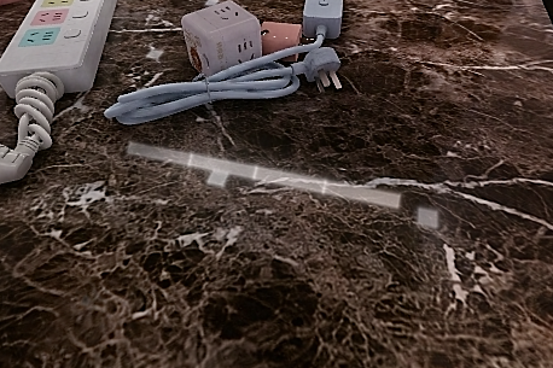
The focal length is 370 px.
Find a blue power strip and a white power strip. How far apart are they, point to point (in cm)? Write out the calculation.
Blue power strip: at (327, 60), depth: about 34.6 cm
White power strip: at (58, 24), depth: about 39.1 cm
Gap in the image plane: about 28.6 cm
Depth gap = 39.1 - 34.6 = 4.5 cm
Total distance = sqrt(gap in the image plane^2 + depth gap^2) = sqrt(28.6^2 + 4.5^2) = 29.0 cm
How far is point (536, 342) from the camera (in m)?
0.211
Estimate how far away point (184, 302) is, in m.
0.227
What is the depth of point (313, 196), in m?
0.280
